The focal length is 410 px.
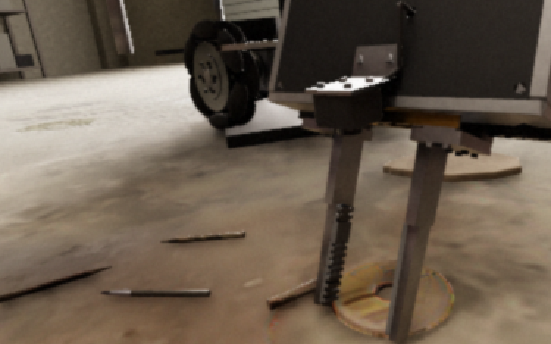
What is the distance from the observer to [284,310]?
24.4cm

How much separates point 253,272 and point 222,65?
410 millimetres

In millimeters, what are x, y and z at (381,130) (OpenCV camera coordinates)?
(165, -65, 614)

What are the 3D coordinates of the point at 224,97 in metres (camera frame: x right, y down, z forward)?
(-0.074, -0.116, 0.649)

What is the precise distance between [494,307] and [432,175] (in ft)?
0.28

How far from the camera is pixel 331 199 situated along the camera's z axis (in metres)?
0.23

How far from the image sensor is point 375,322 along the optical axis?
21.6 cm

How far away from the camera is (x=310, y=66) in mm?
232

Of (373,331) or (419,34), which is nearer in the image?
(419,34)

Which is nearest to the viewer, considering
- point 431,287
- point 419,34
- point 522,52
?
point 522,52

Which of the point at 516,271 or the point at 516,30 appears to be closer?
the point at 516,30

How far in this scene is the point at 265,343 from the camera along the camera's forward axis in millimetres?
222

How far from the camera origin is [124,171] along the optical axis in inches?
22.95

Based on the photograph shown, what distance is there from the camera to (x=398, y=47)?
18.2 cm

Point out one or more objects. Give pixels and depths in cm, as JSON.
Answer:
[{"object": "brown short stick", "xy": [274, 300], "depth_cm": 24.4}, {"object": "slender dark grey rod", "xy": [143, 291], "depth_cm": 28.1}, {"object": "pointed dark brown rod", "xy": [21, 293], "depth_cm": 30.9}]

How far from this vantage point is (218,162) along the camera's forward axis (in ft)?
1.85

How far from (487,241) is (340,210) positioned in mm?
124

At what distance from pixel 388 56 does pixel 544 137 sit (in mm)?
78
